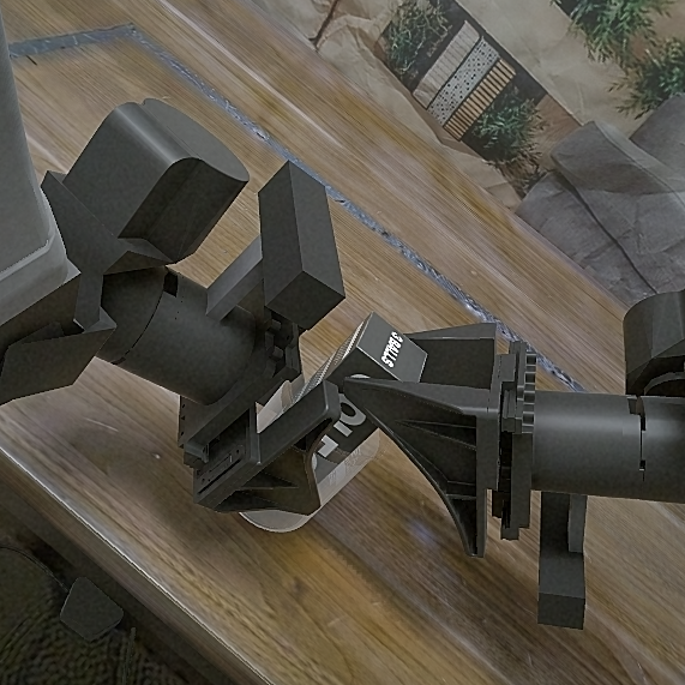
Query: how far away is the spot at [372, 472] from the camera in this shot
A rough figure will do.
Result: 54 centimeters
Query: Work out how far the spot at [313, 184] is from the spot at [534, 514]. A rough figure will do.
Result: 37 centimeters
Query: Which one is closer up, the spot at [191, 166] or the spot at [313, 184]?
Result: the spot at [191, 166]
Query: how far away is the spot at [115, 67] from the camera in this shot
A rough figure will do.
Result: 72 centimeters
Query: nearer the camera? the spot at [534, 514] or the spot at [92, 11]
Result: the spot at [534, 514]
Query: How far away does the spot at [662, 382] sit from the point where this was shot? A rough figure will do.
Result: 41 centimeters
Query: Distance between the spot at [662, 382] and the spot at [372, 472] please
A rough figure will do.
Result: 22 centimeters
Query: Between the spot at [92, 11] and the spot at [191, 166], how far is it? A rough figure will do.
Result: 58 centimeters
